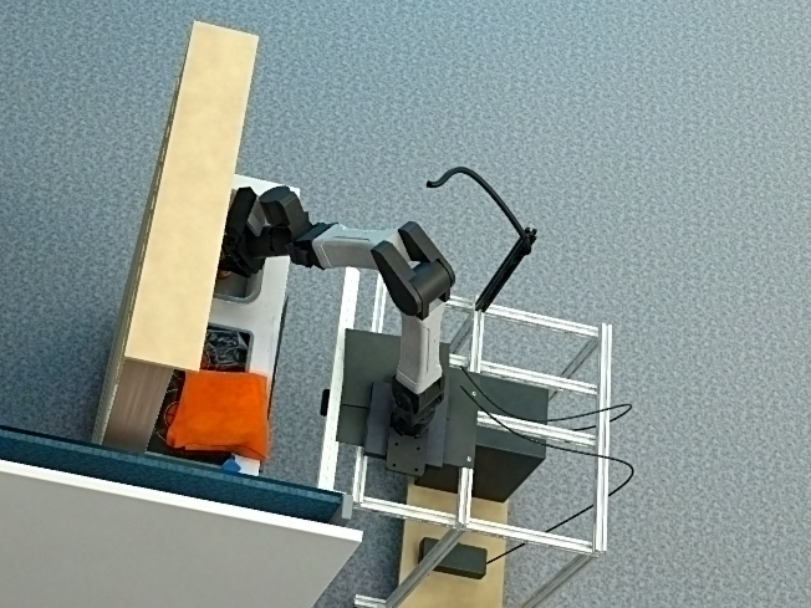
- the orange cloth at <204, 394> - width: 0.16 meters
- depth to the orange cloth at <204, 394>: 2.67 meters
